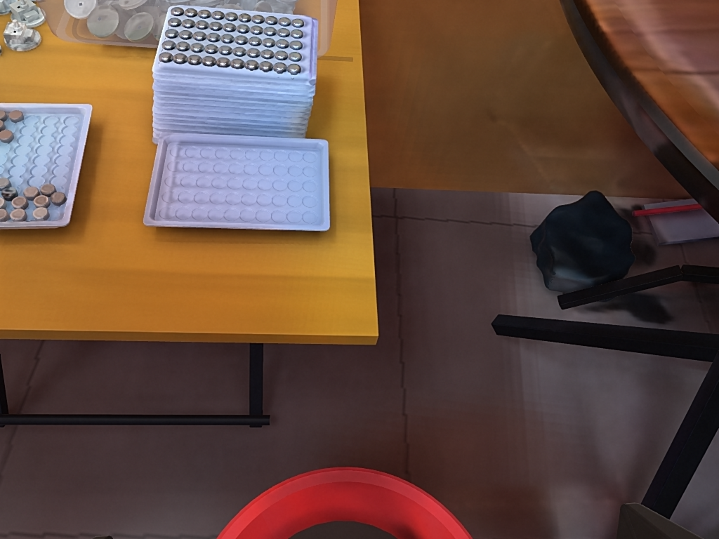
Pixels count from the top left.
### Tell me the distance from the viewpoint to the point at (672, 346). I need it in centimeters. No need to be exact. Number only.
81

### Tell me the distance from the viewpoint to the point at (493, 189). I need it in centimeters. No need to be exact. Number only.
125

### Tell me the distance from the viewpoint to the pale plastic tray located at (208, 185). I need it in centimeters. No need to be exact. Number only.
49

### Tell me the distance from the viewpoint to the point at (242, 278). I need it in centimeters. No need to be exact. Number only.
46

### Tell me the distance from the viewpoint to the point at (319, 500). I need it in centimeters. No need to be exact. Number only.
56

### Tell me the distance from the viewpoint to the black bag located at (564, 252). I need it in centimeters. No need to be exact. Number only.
110

